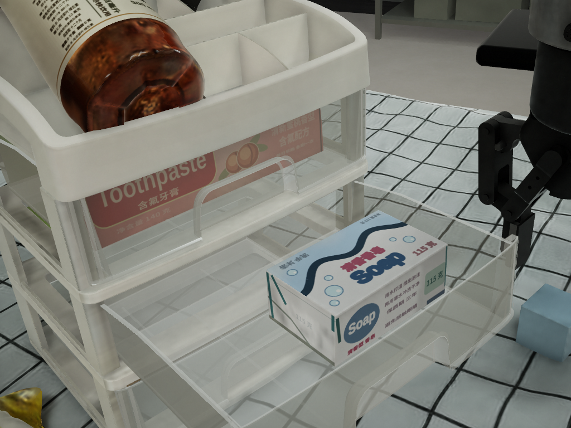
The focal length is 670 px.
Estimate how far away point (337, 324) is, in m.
0.36
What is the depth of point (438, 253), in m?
0.40
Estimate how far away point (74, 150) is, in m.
0.31
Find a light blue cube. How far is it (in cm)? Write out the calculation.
Pixel: (536, 323)
Endpoints: (541, 354), (552, 286)
Size in the image = √((552 - 541)² + (354 - 286)²) = 69 px
True size ≈ 4.9 cm
Distance = focal length · true size / size in the image = 670 · 4.9 / 69 = 47.6 cm
